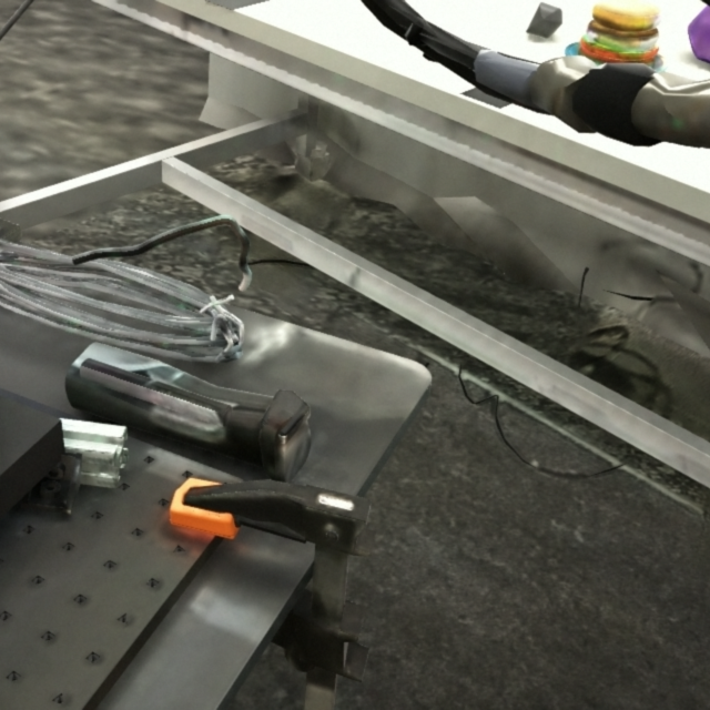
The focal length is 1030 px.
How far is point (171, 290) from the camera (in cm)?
70.0
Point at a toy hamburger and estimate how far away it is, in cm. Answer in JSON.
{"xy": [628, 43], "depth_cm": 98.0}
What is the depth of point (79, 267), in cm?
73.7
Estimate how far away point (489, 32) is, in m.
1.112
